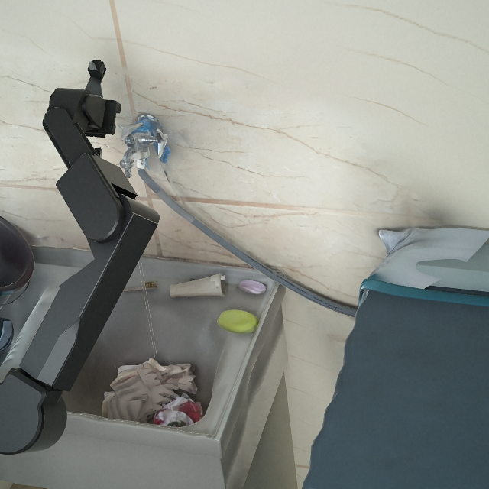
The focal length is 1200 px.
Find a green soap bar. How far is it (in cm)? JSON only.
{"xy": [250, 321], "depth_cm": 260.4}
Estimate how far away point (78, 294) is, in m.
1.991
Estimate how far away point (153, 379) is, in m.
2.644
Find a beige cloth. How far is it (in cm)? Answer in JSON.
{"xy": [143, 399], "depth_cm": 264.0}
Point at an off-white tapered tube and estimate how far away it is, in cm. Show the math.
Position in the image: (215, 286)
Edge pixels: (169, 286), (225, 285)
Span in pixels = √((225 − 169)² + (286 − 285)²) = 56 px
True span ≈ 12.6 cm
Distance from the camera = focal length × true span ÷ span in pixels = 1200 × 12.6 ÷ 56 = 270.0 cm
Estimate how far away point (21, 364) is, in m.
2.020
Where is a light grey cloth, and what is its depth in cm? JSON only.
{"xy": [396, 237], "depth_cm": 251.3}
